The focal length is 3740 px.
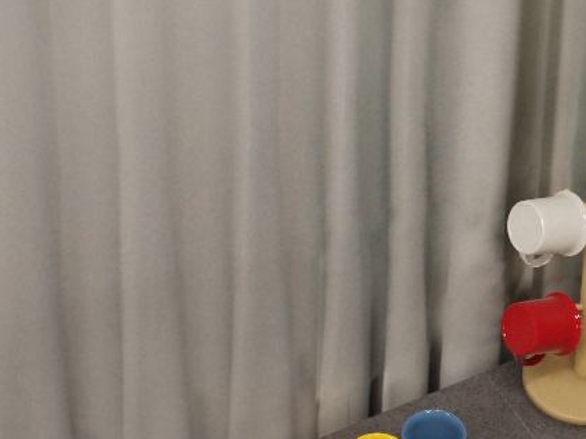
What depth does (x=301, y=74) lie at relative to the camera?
407.9cm

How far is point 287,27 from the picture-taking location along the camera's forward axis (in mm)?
4017

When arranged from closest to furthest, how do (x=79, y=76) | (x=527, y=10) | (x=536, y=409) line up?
(x=79, y=76), (x=527, y=10), (x=536, y=409)

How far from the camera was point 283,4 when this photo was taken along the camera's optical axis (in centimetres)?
399.0

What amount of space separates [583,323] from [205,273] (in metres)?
0.51

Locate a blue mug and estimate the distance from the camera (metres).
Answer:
(435,427), 4.452 metres

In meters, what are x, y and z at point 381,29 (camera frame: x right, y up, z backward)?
(0.097, 0.208, -4.094)

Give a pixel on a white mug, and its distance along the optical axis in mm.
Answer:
[564,218], 4292 mm

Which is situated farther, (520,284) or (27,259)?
(520,284)

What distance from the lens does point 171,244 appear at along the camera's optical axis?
13.663ft

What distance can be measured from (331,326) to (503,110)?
338 mm

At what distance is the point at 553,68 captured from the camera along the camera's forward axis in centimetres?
428.4

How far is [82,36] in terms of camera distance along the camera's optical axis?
387.4cm

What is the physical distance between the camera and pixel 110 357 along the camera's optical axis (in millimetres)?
4246

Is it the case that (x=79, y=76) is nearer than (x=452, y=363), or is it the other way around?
(x=79, y=76)

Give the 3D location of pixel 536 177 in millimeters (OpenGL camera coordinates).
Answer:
(287, 49, -4406)

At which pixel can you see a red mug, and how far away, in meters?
(542,334), 4.403 meters

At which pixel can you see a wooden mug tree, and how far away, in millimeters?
[574, 384], 4538 millimeters

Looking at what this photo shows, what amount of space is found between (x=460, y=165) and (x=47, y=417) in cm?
55.6

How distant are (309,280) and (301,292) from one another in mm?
19

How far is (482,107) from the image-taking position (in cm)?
426.9
